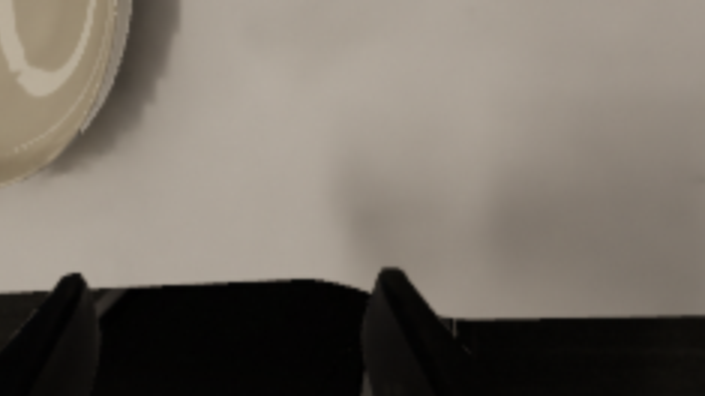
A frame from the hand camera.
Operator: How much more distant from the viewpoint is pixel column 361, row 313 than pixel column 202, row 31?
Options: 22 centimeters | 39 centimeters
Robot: 39 centimeters
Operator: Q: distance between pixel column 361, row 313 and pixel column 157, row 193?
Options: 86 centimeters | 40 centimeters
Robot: 40 centimeters
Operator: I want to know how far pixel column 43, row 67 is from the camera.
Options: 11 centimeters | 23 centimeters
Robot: 23 centimeters
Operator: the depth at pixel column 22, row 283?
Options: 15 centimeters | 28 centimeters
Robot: 28 centimeters
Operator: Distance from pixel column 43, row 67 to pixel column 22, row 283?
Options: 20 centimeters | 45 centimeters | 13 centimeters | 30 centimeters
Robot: 13 centimeters
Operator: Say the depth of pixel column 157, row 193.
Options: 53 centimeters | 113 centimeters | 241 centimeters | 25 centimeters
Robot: 25 centimeters
